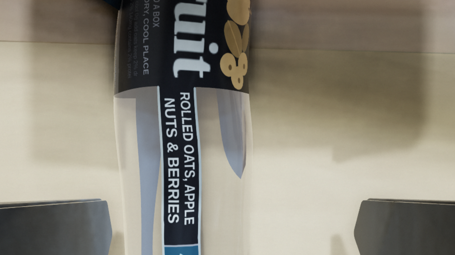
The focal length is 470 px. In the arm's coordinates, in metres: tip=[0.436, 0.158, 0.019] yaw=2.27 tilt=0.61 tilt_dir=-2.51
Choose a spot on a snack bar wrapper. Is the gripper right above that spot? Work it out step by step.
Snack bar wrapper: at (173, 2)
Spot straight below the gripper: (229, 207)
Offset right in the image ≈ -0.014 m
Offset up in the image ≈ 0.053 m
Image right, in the arm's axes = (cos(yaw), sin(yaw)) = (cos(2.27), sin(2.27)) = (-0.644, 0.765)
Image up, in the arm's axes = (-sin(yaw), cos(yaw)) = (-0.765, -0.644)
Move = offset right × image right + offset up × image up = -0.014 × (-0.644, 0.765) + 0.053 × (-0.765, -0.644) = (-0.032, -0.045) m
New position = tip + move = (0.436, 0.158) + (-0.032, -0.045) = (0.404, 0.113) m
Distance to move = √((-0.032)² + (-0.045)²) = 0.055 m
Lined up (within 0.02 m)? 0.055 ≥ 0.02, so no
